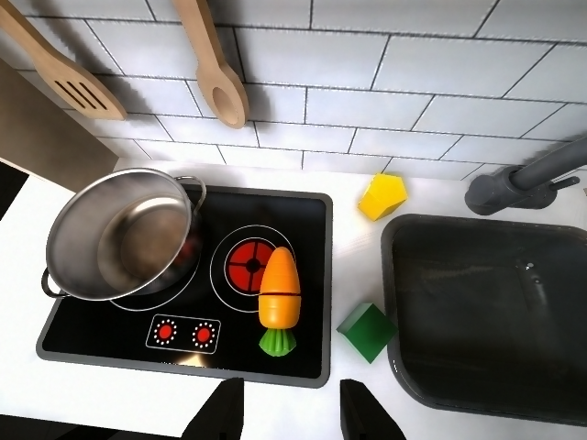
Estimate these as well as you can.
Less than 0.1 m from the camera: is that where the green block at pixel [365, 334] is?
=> no
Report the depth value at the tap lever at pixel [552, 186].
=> about 0.205 m
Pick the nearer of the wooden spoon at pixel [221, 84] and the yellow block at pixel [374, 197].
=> the wooden spoon
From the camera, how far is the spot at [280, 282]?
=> about 0.179 m
